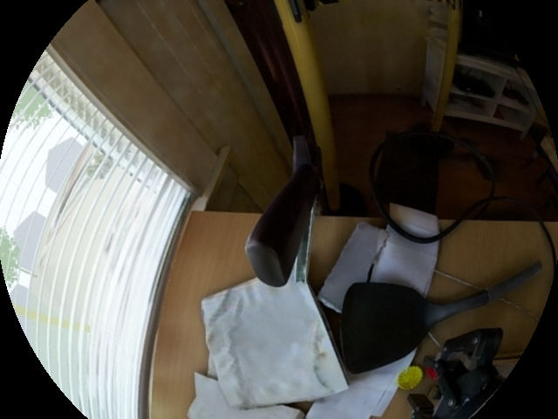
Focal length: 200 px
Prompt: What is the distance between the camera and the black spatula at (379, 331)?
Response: about 15.1cm

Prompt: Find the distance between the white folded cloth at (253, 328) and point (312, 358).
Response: about 8.0cm

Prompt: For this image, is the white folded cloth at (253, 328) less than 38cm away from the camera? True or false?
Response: true

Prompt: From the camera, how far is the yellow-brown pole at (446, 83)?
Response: about 61.9cm

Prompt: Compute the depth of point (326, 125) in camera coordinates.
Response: about 53.0cm

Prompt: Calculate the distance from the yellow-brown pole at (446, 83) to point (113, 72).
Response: about 134.6cm

